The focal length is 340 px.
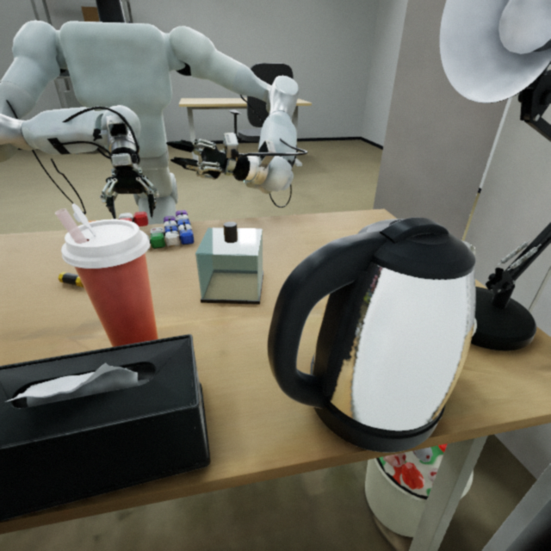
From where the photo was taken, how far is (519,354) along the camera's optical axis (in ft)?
1.610

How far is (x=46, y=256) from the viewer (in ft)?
2.377

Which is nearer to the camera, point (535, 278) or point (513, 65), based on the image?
point (513, 65)

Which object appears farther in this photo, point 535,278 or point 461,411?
point 535,278

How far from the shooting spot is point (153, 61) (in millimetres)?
1030

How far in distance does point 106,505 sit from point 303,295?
279mm

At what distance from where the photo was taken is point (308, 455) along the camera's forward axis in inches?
14.17

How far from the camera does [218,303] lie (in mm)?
589

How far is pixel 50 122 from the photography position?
85.8 cm

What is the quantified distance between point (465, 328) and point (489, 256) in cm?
103.4

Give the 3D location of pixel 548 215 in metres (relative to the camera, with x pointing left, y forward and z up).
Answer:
(-0.740, 0.912, 0.162)

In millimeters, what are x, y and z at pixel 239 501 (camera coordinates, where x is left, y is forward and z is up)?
(105, 993, -666)

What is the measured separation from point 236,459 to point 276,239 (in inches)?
20.96

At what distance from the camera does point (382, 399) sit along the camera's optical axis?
320 mm

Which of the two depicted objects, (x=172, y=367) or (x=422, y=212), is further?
(x=422, y=212)

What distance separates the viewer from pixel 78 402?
0.301 metres

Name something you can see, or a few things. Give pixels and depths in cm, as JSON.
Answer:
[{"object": "blue white blocks", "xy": [184, 236], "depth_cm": 76.2}, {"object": "cup lid", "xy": [111, 234], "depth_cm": 38.4}, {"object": "translucent case", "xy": [230, 256], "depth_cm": 54.0}]

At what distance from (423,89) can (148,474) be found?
1.342 meters
